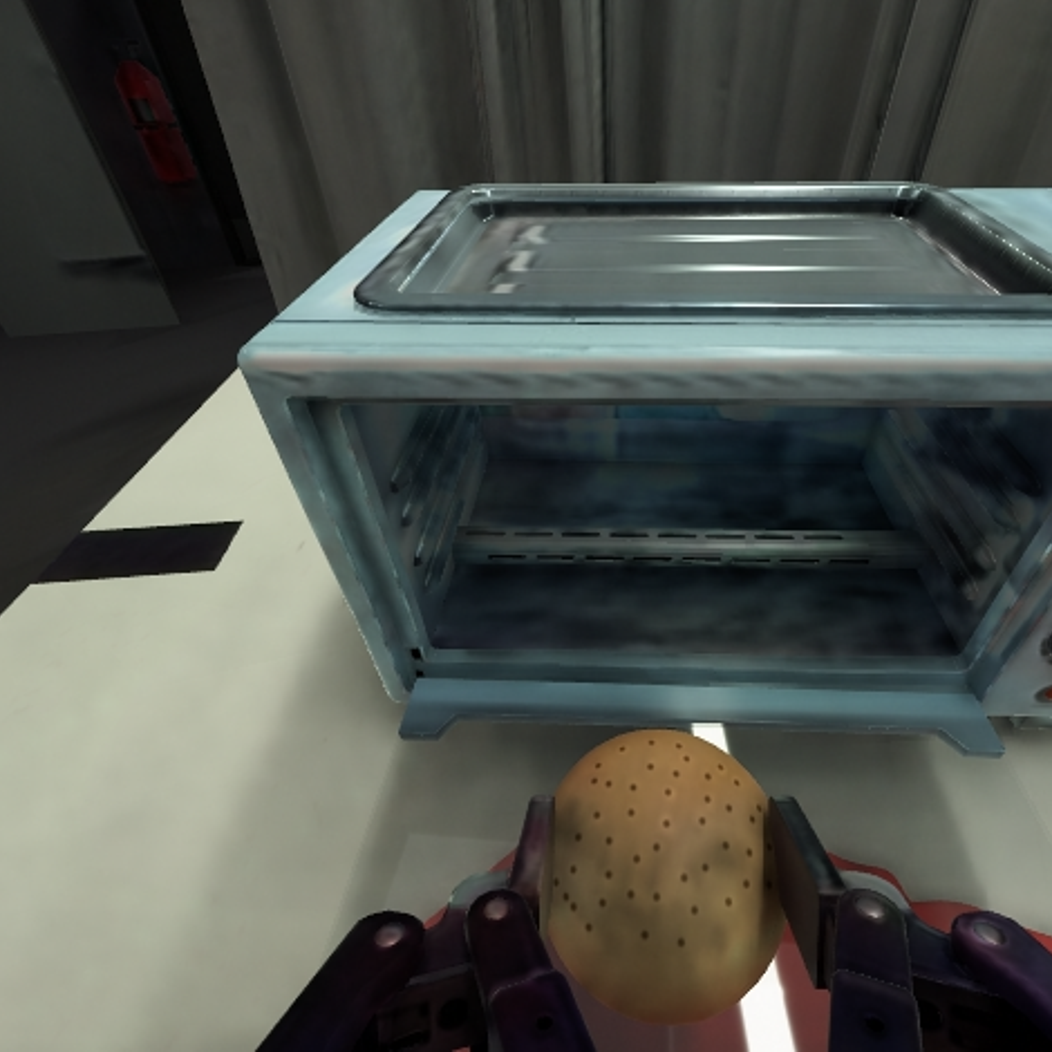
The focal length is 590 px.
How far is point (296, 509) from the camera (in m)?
0.427
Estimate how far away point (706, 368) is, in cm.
15.6
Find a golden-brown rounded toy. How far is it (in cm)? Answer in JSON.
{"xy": [652, 824], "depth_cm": 14.7}
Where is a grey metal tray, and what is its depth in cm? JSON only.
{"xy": [878, 258], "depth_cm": 22.9}
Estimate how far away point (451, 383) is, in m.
0.161
